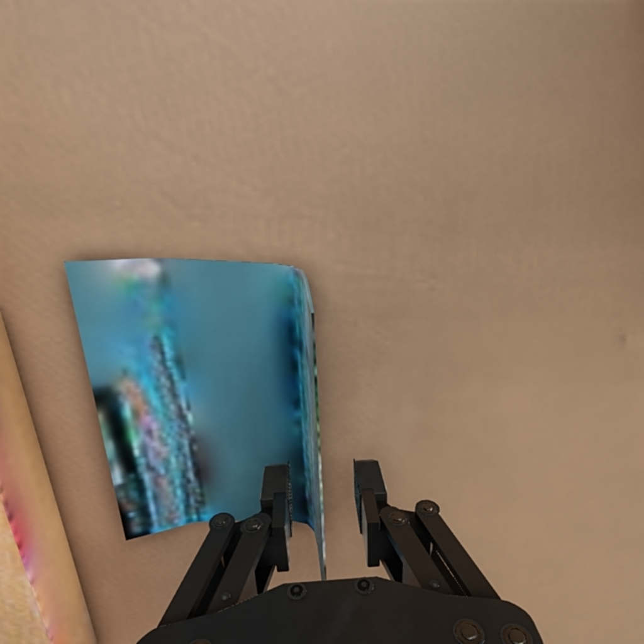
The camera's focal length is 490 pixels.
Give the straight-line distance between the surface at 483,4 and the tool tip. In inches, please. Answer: The gap is 6.3 inches.
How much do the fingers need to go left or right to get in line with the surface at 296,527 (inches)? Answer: I'd say 0.4 inches left.
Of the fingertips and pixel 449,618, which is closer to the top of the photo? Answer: The fingertips are closer to the top edge than pixel 449,618.
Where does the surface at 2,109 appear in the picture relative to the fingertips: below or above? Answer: The surface at 2,109 appears above the fingertips in the picture.
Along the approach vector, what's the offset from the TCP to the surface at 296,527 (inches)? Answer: It's 0.9 inches.
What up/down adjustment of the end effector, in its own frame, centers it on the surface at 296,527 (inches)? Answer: Move 1.9 inches down.
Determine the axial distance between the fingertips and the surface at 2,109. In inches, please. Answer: 0.9 inches.
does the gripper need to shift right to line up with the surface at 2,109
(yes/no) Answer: No.
